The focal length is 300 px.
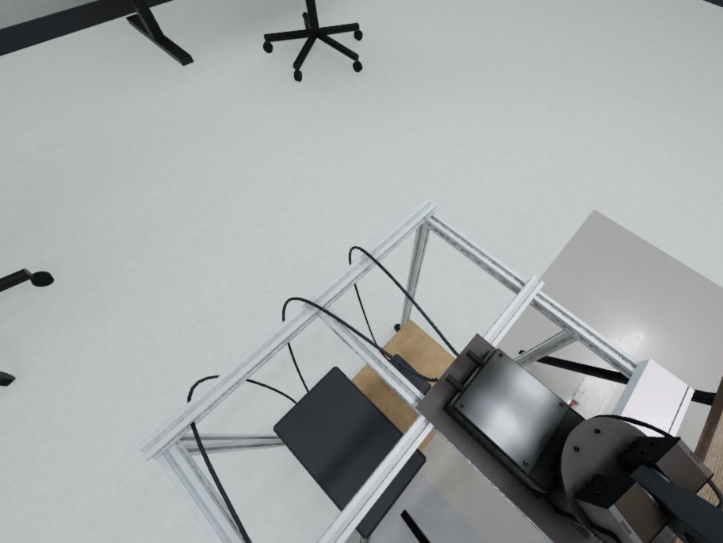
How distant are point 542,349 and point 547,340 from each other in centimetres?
2.2

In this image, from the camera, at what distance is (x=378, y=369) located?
397 mm

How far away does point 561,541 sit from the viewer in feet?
0.888

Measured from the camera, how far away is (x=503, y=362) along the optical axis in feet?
1.064

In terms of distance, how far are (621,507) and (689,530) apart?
3.7cm

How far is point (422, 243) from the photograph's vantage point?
1.888 ft

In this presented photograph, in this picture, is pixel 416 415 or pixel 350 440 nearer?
pixel 350 440

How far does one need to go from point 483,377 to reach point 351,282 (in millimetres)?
221

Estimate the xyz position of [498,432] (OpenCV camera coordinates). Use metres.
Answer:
(0.145, 0.170, 0.291)

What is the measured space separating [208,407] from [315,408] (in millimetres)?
251

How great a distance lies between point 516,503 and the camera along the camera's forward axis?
29.0 cm

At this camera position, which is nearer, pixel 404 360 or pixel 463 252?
pixel 463 252

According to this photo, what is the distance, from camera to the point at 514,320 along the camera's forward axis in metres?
0.394

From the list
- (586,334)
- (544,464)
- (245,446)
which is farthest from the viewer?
(245,446)

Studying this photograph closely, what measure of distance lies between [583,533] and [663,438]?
14.2 cm

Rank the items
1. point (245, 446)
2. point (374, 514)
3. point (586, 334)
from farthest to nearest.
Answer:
1. point (245, 446)
2. point (374, 514)
3. point (586, 334)

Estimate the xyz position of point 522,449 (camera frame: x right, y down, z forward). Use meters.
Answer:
(0.167, 0.184, 0.281)

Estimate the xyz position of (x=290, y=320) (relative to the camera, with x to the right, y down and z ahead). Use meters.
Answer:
(-0.088, 0.070, 0.420)

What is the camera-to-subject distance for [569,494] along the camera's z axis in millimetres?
233

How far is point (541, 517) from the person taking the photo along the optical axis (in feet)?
0.925

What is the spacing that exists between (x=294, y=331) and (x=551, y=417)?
0.322 metres

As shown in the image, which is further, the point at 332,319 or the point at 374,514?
the point at 374,514

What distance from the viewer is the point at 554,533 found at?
27.4cm
